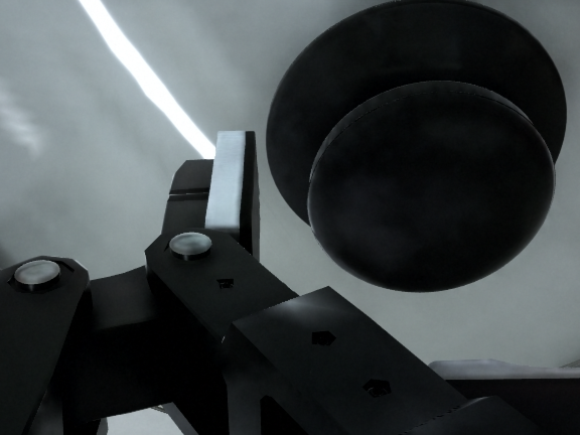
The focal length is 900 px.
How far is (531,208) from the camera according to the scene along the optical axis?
0.160 meters

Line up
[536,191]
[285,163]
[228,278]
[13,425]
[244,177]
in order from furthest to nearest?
[285,163], [536,191], [244,177], [228,278], [13,425]

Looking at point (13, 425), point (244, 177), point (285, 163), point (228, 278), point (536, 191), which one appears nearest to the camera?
point (13, 425)

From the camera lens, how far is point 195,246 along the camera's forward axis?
11.3 centimetres

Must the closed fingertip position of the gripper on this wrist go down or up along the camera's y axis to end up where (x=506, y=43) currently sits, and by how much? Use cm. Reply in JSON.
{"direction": "up", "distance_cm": 2.1}

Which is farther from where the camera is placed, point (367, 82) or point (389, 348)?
point (367, 82)

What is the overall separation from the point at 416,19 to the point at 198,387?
0.081 metres

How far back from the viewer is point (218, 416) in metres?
0.116

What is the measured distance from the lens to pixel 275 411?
9.4cm

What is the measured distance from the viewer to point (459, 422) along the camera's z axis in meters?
0.075

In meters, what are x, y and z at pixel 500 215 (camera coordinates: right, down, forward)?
(0.037, 0.000, 0.159)

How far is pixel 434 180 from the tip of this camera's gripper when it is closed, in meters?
0.015

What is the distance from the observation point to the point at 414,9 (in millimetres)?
162

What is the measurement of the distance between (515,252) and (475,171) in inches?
0.90

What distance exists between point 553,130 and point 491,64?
0.022 m

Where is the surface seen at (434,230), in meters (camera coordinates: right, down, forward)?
(0.026, 0.002, 0.159)

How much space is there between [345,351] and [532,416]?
0.020 m

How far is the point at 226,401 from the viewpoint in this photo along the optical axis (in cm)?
11.8

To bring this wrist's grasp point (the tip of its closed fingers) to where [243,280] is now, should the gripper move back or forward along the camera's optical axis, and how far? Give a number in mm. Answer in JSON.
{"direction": "back", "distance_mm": 58}

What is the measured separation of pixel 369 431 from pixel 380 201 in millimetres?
81

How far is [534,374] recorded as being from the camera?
0.095m

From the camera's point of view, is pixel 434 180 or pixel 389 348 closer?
pixel 389 348

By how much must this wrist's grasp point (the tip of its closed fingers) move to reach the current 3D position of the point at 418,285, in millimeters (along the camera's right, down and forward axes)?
(-4, 24, 4)

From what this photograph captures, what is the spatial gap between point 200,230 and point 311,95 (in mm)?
59

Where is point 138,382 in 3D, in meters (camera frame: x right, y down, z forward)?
(-0.019, 0.021, 0.113)

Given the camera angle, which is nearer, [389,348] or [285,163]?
[389,348]

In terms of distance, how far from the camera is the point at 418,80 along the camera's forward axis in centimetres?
16.4
